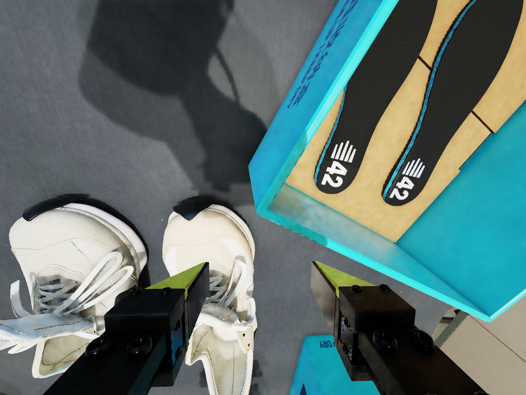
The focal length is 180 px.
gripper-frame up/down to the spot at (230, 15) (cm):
up by 23
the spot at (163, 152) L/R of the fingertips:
left
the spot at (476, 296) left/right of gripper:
right
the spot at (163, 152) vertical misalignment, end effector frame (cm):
up by 9
